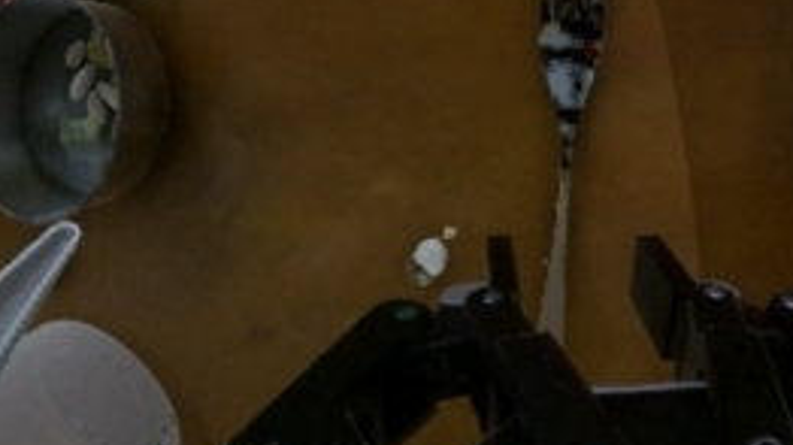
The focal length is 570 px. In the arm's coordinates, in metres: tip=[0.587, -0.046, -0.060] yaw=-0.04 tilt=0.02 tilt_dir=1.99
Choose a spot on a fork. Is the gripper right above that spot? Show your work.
Fork: at (582, 37)
Where the gripper would land: (557, 221)
Offset right in the picture: about 0.007 m
Offset up in the picture: about 0.066 m
Picture right, in the arm's axes = (cos(yaw), sin(yaw)) = (cos(-0.04), sin(-0.04)) = (0.999, -0.040)
Picture up, in the arm's axes = (-sin(yaw), cos(yaw)) = (0.040, 0.999)
Move = offset right * picture right + offset up * picture up = 0.007 * (0.999, -0.040) + 0.066 * (0.040, 0.999) = (0.010, 0.066) m
Goal = tip + move = (0.587, -0.046) + (0.010, 0.066) = (0.597, 0.020) m
Length of the move = sqrt(0.010^2 + 0.066^2) = 0.067 m
Lined up (within 0.02 m)? 0.067 >= 0.02, so no
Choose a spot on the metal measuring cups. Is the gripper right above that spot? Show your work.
Metal measuring cups: at (22, 131)
Where the gripper would land: (557, 221)
Offset right in the picture: about -0.226 m
Offset up in the picture: about 0.043 m
Picture right, in the arm's axes = (cos(yaw), sin(yaw)) = (cos(-0.04), sin(-0.04)) = (0.999, -0.040)
Picture up, in the arm's axes = (-sin(yaw), cos(yaw)) = (0.040, 0.999)
Move = offset right * picture right + offset up * picture up = -0.226 * (0.999, -0.040) + 0.043 * (0.040, 0.999) = (-0.224, 0.052) m
Goal = tip + move = (0.587, -0.046) + (-0.224, 0.052) = (0.363, 0.006) m
Length of the move = sqrt((-0.224)^2 + 0.052^2) = 0.230 m
Lined up (within 0.02 m)? 0.230 >= 0.02, so no
